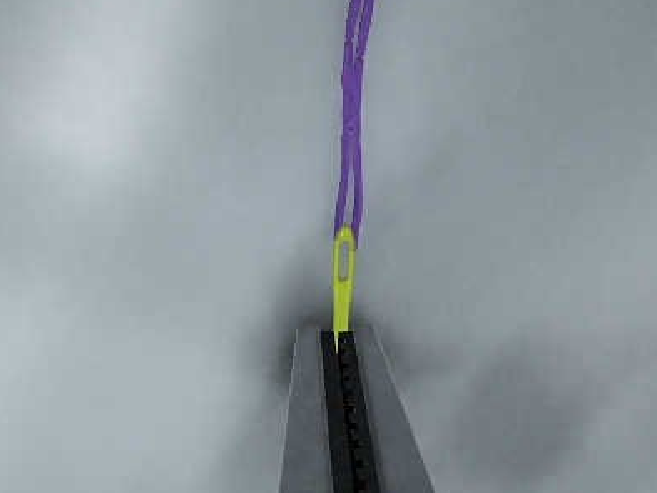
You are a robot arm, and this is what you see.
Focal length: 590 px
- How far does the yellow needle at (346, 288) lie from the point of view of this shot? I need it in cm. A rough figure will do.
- 12 centimeters.
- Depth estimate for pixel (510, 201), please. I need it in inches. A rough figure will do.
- 5 inches.
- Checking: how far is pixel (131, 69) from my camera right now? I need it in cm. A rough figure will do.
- 10 centimeters.
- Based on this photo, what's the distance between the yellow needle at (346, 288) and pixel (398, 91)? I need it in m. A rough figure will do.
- 0.04 meters.
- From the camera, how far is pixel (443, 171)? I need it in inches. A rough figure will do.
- 4 inches.
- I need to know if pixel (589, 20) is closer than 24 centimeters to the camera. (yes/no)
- Yes.
